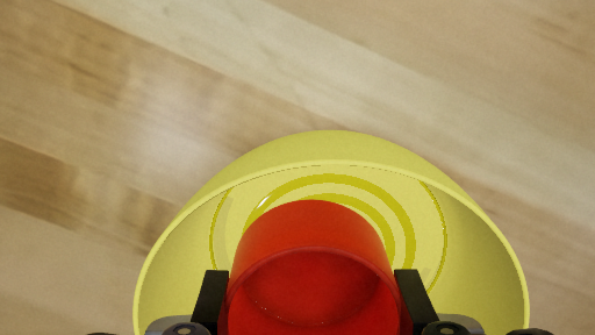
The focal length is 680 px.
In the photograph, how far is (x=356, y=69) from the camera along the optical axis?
0.21 m

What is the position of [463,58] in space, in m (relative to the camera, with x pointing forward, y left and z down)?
(0.212, -0.052, -0.034)

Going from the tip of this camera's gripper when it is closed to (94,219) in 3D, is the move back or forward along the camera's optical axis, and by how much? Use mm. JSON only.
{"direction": "forward", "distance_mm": 28}

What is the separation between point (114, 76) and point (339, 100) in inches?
2.86

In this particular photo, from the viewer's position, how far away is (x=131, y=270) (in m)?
0.25

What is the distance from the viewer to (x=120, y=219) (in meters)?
0.24

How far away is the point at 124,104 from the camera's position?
221mm

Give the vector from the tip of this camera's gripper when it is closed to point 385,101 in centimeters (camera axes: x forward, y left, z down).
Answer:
(0.4, -2.4, -6.1)

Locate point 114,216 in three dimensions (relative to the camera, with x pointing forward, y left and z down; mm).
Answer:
(243, 66, 18)

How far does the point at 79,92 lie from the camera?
0.22 meters

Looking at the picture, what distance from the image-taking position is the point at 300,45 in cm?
21.1

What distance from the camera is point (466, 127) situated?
0.22m

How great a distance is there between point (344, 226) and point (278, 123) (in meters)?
0.04

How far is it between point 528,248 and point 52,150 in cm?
17.2

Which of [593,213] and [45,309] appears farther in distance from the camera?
[45,309]

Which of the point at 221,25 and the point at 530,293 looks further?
the point at 530,293

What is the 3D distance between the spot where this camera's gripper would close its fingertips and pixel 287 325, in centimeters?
2.3

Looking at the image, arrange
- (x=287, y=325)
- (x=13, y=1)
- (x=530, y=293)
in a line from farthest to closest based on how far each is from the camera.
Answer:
(x=530, y=293) > (x=287, y=325) > (x=13, y=1)

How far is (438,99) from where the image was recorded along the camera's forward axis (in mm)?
219

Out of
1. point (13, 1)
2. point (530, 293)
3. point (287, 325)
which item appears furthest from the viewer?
point (530, 293)

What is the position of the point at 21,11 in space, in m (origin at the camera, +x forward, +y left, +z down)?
(0.207, 0.084, -0.048)

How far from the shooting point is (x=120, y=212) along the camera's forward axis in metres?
0.24

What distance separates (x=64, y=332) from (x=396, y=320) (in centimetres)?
14.3

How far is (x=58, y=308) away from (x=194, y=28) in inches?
5.04

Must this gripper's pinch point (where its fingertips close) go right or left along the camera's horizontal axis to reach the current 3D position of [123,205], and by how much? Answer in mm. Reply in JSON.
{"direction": "left", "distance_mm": 66}

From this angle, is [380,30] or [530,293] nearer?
[380,30]

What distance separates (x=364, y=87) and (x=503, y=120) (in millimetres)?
48
